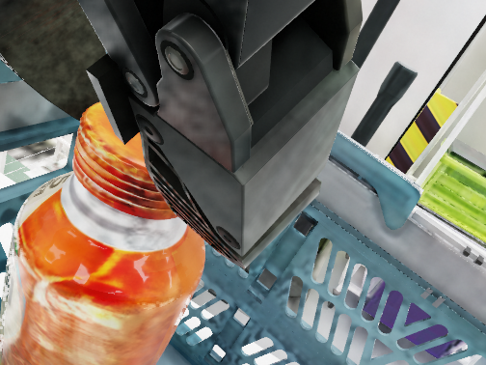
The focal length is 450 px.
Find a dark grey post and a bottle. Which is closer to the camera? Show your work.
Dark grey post: at (394, 92), depth ≈ 131.0 cm
Bottle: at (62, 298), depth ≈ 13.2 cm
Compare the depths: 13.2 < 131.0
Closer to the camera: bottle
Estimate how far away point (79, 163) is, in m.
0.125
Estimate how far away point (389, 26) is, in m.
1.752
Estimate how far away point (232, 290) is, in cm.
33.5
